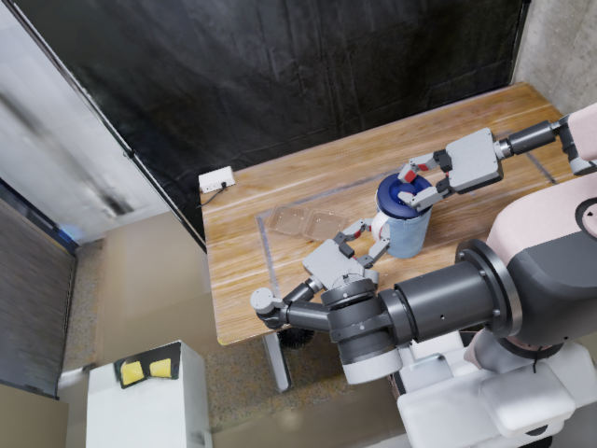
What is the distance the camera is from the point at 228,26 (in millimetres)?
1198

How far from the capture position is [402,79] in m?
1.535

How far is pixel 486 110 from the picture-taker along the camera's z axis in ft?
5.267

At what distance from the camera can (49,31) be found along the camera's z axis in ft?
3.430

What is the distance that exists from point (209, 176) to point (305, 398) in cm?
117.3

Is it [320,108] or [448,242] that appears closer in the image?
[448,242]

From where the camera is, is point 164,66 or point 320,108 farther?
point 320,108

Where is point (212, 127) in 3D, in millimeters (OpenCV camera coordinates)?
(-323, -362, 1449)

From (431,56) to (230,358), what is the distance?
5.707ft

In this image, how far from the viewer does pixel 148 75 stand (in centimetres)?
122.6

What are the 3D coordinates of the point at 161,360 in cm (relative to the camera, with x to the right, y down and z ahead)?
(-63.7, 63.7, 180.3)

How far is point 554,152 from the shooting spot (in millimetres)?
1426

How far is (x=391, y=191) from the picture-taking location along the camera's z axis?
1116 millimetres

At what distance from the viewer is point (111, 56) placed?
3.766 ft

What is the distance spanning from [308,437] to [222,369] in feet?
1.854

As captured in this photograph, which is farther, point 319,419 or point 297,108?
point 319,419

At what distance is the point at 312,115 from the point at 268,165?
0.930ft

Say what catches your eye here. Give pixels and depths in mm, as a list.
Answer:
- clear plastic container (290, 216): 1471 mm
- white power outlet box (220, 175): 1593 mm
- light blue pitcher (404, 237): 1146 mm
